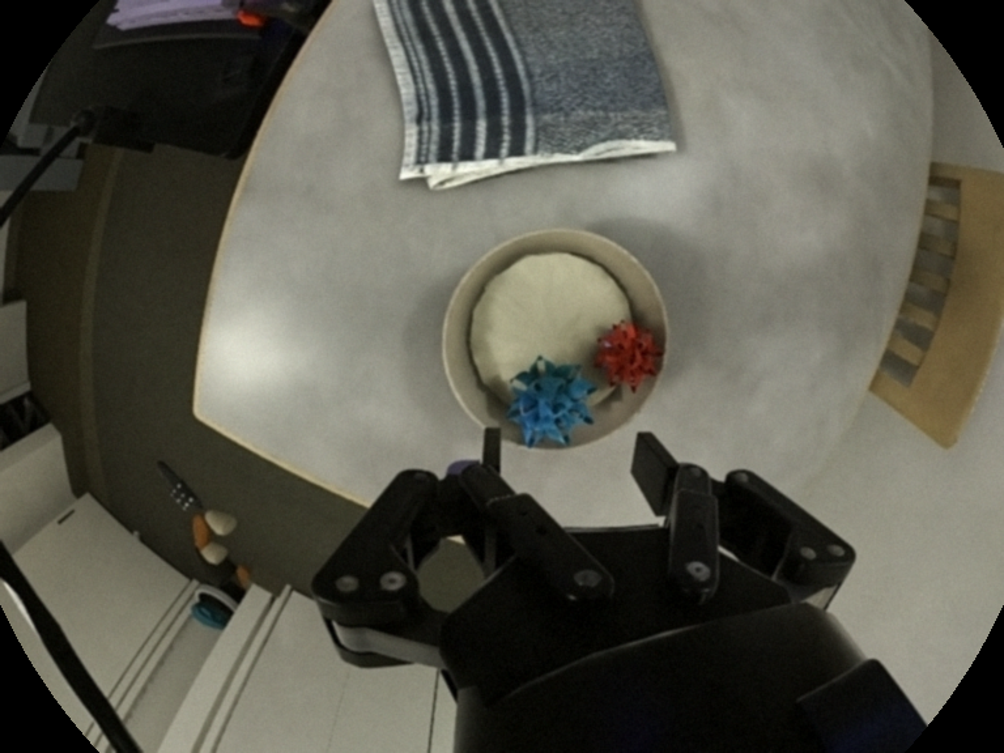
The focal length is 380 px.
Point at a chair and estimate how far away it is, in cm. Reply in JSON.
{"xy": [931, 400], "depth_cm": 25.6}
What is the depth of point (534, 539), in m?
0.080
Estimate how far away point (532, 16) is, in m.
0.217
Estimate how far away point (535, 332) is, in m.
0.266
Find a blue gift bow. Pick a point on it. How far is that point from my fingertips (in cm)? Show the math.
Where the fingertips would meet: at (568, 444), depth ≈ 16.9 cm
Blue gift bow: at (547, 409), depth ≈ 23.5 cm
Forward = object depth - fingertip depth = 23.5 - 16.9 = 6.6 cm
Right of the fingertips ≈ -0.2 cm
Down from the fingertips ≈ -1.0 cm
Total distance = √(forward² + right² + down²) = √(6.6² + (-0.2)² + (-1.0)²) = 6.7 cm
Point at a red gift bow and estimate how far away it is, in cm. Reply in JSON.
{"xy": [632, 344], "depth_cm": 24.0}
